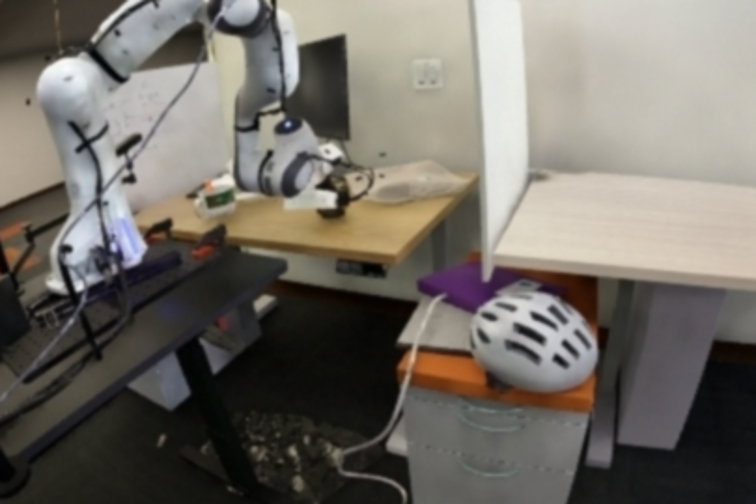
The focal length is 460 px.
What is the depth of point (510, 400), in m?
0.797
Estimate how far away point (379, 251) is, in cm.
102.3
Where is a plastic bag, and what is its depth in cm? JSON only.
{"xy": [424, 172], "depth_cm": 157.4}
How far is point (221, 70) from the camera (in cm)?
198.9
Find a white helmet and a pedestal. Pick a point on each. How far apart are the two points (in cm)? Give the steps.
White helmet: pixel (559, 344), depth ≈ 73.6 cm
Pedestal: pixel (450, 439), depth ≈ 90.9 cm
Difference in the image plane ≈ 29.4 cm
Depth difference = 90.9 − 73.6 = 17.3 cm
Straight-line distance = √(difference in the image plane² + depth difference²) = √(29.4² + 17.3²) = 34.1 cm
